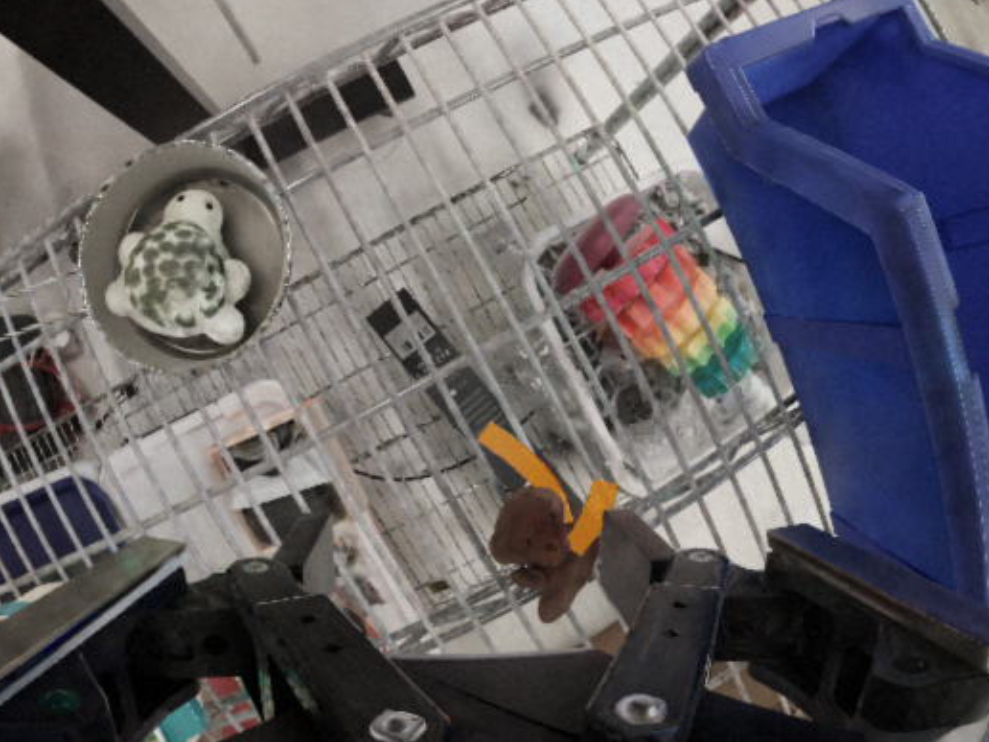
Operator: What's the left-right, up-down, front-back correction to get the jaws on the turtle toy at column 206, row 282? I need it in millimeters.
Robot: 97 left, then 74 up, then 65 forward
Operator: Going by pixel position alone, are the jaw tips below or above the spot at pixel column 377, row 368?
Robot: below
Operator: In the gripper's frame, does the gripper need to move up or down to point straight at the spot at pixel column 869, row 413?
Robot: up
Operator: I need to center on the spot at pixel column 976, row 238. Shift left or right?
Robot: right
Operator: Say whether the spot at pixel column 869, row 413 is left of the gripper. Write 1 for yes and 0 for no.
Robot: 0
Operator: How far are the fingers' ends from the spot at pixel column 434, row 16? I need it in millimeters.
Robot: 226
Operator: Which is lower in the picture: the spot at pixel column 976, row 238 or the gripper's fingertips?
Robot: the gripper's fingertips
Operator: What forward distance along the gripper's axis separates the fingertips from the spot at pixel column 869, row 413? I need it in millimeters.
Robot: 36
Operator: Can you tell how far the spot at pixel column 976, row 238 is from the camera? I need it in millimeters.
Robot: 202
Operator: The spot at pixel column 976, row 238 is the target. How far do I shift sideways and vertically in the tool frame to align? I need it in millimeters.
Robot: 248 right, then 94 up
